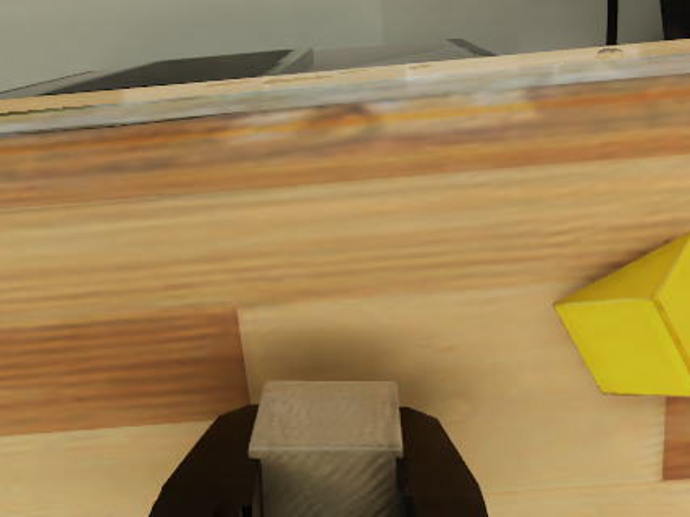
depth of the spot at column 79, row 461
Roughly 204 mm from the viewpoint.
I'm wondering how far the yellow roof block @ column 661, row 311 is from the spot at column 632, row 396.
Roughly 39 mm.
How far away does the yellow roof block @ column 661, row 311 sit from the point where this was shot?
About 164 mm from the camera.
